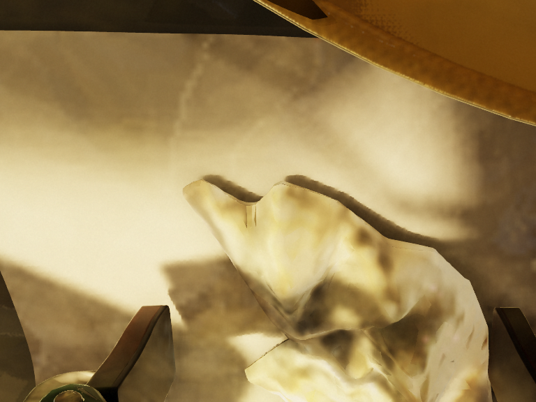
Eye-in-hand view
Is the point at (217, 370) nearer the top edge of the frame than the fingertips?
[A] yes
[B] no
[B]
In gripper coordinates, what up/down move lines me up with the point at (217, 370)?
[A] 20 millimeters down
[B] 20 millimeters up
[A]
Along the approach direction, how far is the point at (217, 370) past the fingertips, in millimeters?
6 millimeters
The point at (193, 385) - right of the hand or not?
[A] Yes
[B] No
[B]
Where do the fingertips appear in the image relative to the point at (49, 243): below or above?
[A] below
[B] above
[A]
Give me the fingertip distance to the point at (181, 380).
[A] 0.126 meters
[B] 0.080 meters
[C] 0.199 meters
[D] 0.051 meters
[D]
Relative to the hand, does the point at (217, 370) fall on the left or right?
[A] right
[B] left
[B]
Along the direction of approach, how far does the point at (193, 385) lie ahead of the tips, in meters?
0.006 meters
